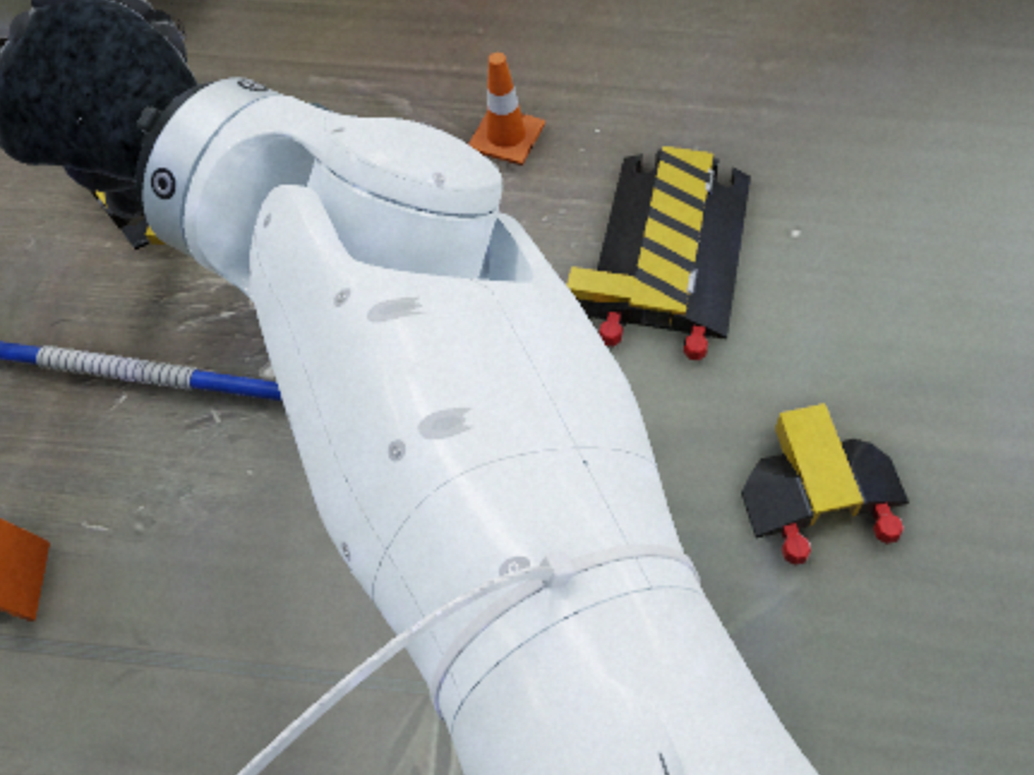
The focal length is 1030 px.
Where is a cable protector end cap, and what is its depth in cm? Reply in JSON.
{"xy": [812, 449], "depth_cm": 56.5}
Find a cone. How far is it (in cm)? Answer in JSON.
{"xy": [3, 589], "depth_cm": 51.9}
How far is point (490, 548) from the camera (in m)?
0.281
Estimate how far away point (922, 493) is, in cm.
57.3
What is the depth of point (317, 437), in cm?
33.3
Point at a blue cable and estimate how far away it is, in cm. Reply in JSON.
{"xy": [142, 370], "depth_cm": 60.3}
